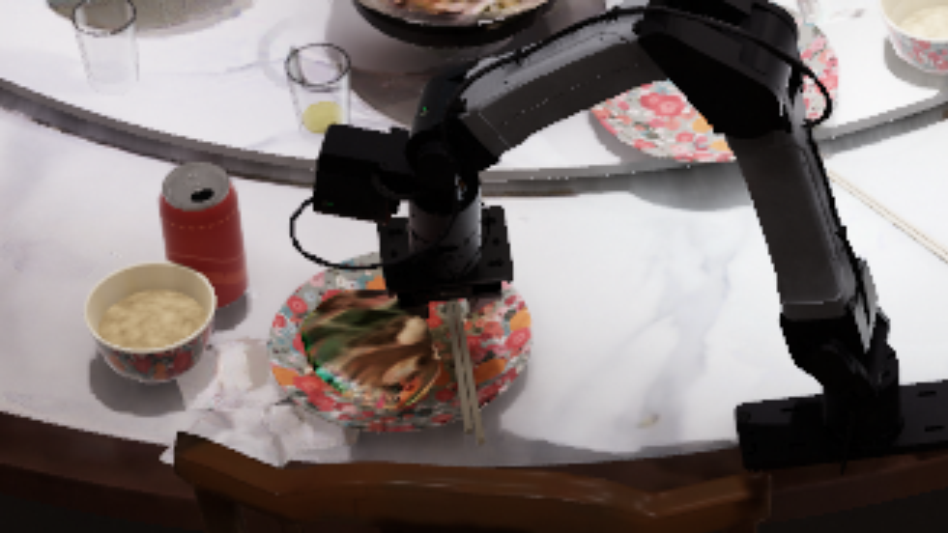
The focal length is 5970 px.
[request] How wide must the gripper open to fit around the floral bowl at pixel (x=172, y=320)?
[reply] About 0.11 meters
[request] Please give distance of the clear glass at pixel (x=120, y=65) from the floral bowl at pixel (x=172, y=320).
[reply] About 0.29 meters
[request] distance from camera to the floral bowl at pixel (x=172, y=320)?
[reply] About 4.82 meters
